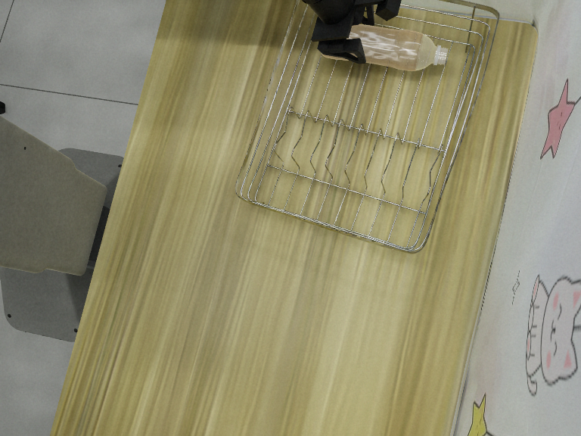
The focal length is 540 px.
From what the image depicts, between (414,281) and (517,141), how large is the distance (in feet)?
0.96

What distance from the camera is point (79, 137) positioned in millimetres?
1829

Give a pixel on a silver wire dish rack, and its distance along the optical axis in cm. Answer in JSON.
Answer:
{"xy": [243, 199], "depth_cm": 83.2}

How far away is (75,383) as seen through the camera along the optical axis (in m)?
0.91

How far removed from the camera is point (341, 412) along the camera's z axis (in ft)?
2.78

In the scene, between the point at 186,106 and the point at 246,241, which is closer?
the point at 246,241

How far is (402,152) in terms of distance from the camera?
0.92m

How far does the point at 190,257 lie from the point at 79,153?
67.4 cm

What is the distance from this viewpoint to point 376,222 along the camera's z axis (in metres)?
0.90

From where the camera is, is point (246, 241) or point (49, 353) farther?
point (49, 353)

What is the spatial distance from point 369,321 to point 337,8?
482 millimetres

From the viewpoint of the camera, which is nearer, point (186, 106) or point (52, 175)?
point (52, 175)

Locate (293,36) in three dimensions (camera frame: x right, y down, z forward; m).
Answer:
(0.006, -0.332, 0.993)

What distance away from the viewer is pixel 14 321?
4.421 ft

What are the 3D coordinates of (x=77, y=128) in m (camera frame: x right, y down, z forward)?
(-0.721, -0.304, 1.837)

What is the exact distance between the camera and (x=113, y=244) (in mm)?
950

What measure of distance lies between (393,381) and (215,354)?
28.8cm

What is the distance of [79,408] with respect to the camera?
0.90 m
